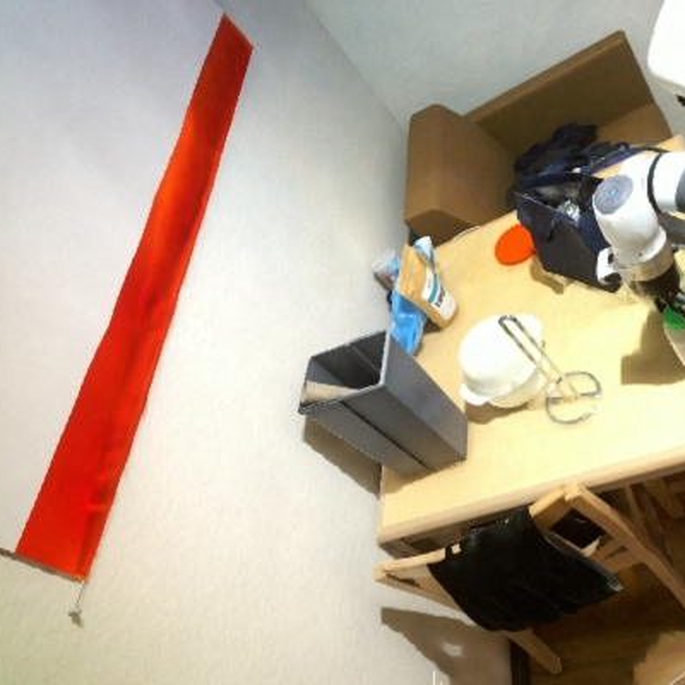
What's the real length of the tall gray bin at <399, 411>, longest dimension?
37 cm
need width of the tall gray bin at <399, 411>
23 cm
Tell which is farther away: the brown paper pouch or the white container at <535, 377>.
the brown paper pouch
